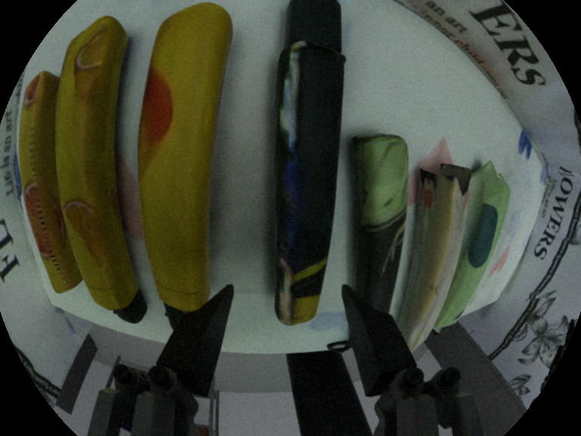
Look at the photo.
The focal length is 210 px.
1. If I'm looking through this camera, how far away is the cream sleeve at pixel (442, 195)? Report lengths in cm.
14 cm
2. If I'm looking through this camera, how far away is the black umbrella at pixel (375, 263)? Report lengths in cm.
15 cm
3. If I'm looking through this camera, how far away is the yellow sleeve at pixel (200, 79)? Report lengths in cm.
8 cm
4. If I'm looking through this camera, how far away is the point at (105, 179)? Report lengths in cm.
11 cm
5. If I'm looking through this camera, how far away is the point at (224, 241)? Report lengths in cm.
17 cm
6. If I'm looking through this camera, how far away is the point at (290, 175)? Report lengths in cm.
12 cm
